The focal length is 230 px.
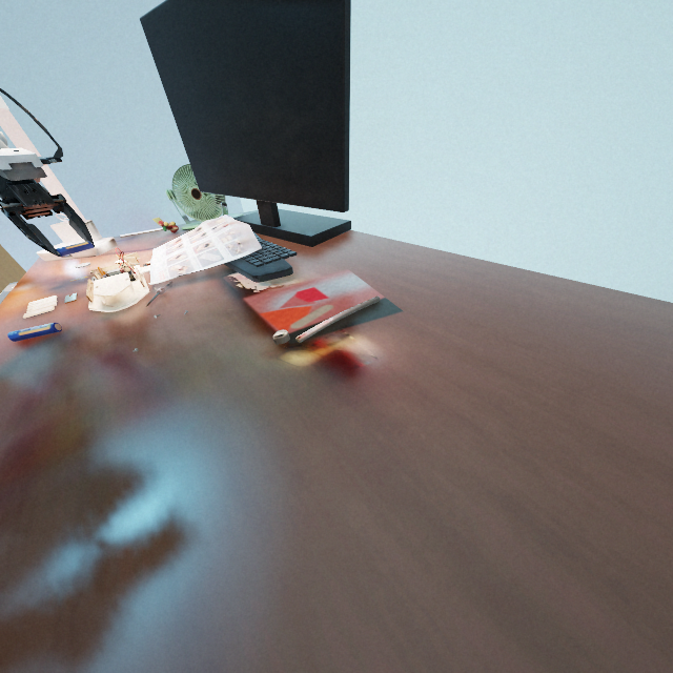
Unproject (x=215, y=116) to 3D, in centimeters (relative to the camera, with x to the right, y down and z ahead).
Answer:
(-26.1, -47.4, 49.5)

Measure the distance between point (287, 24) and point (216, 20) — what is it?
0.17 metres

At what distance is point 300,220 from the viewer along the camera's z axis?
64.4 centimetres

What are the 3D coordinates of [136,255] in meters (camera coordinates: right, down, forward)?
(-0.484, -0.197, 0.556)

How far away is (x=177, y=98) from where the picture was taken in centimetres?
53.2

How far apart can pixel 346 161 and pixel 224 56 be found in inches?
11.74

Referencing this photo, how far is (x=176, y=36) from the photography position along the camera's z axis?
1.468ft

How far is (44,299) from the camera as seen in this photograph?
40.6cm

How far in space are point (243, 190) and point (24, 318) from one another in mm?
466

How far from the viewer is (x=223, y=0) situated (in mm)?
363

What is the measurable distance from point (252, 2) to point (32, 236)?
0.51 meters

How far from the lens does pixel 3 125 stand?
50.3cm

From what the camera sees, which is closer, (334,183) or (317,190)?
(334,183)

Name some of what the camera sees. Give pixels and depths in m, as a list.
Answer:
- instruction sheet (190, 248): 0.516 m
- pale wooden boat model (115, 285): 0.381 m
- black monitor (216, 59): 0.423 m
- black keyboard (255, 263): 0.440 m

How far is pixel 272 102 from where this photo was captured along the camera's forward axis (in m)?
0.40

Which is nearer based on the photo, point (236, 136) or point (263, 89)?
point (263, 89)

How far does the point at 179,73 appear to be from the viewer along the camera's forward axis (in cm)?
49.0

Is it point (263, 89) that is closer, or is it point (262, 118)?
point (263, 89)
